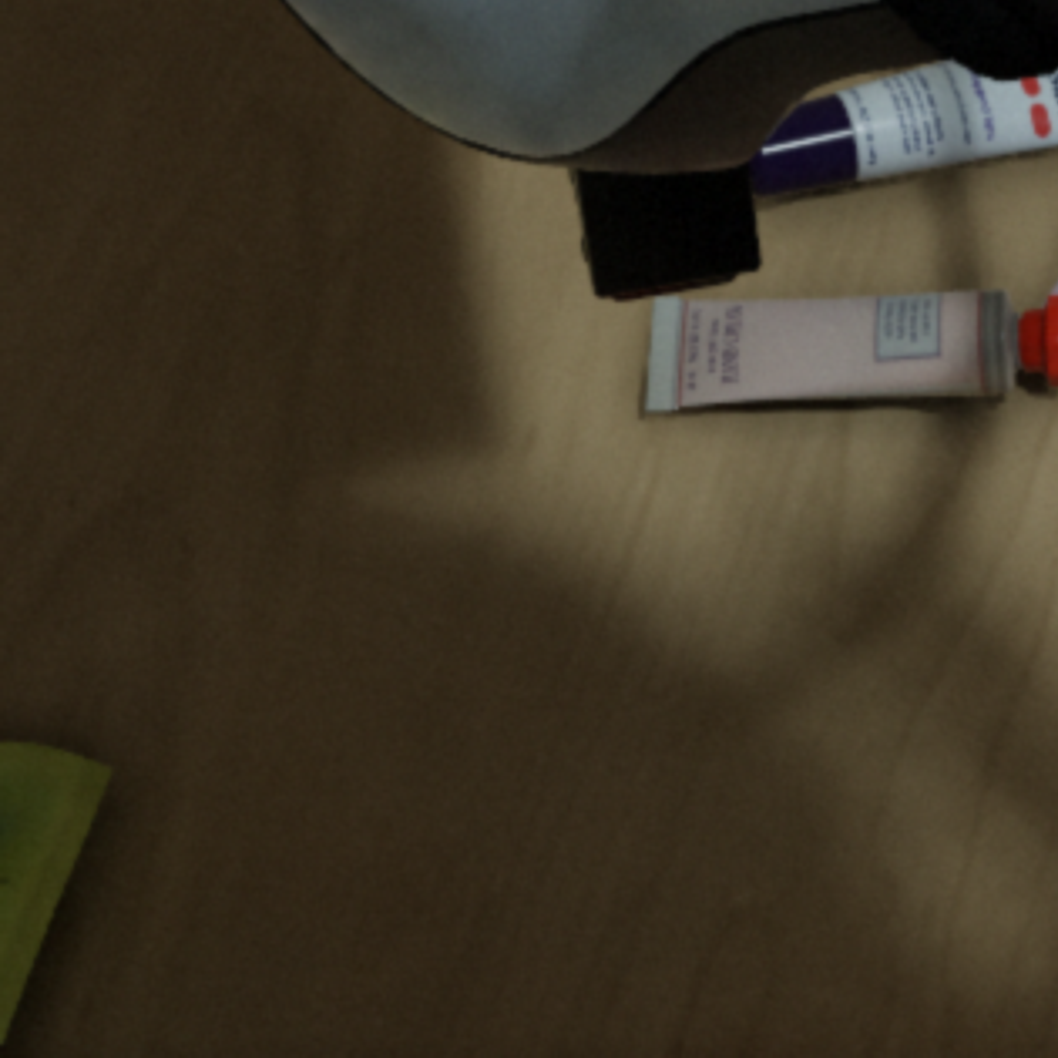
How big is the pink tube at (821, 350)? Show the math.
Physical size ~ 7.2 cm
Endpoints: (648, 354), (1017, 346)
Apparent size = sqrt((1017 - 648)**2 + (354 - 346)**2) = 369 px
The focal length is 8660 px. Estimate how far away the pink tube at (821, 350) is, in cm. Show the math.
Depth = focal length * physical size / apparent size = 8660 * 7.2 / 369 = 169.0 cm
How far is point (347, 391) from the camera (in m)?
1.66
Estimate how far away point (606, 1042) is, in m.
1.58
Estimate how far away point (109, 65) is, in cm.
170.3
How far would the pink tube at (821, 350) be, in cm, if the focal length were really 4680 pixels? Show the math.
Depth = focal length * physical size / apparent size = 4680 * 7.2 / 369 = 91.3 cm
